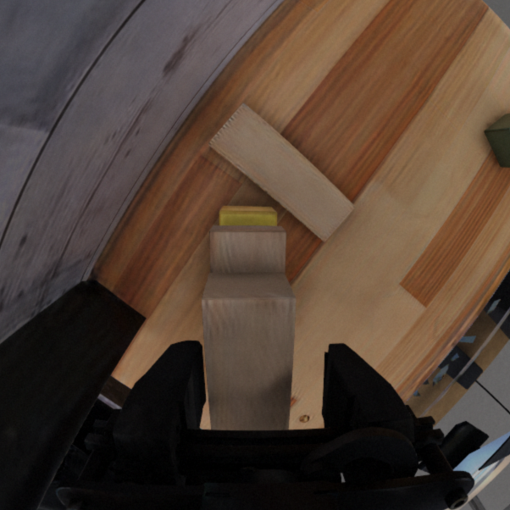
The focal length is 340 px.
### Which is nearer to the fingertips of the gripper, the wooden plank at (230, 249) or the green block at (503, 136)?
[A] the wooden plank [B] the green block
A

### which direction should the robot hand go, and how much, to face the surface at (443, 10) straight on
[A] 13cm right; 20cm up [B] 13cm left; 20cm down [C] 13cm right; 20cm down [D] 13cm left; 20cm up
A

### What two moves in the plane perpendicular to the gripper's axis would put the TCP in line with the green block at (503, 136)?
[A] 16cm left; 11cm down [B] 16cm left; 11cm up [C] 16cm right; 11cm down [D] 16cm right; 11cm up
D

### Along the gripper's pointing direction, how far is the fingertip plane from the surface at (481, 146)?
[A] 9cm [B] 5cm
A

